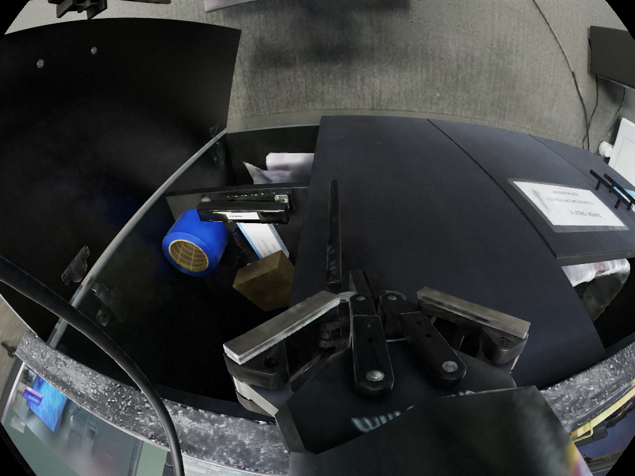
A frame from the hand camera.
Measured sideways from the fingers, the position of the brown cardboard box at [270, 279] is eleven centimetres to the left.
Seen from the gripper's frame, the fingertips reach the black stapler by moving thirteen centimetres to the left, two centimetres up and twenty-three centimetres forward.
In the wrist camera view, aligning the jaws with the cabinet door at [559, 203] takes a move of thirty-eight centimetres to the right and five centimetres up.
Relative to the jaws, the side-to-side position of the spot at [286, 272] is eight centimetres to the left.
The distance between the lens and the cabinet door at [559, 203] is thirty centimetres.
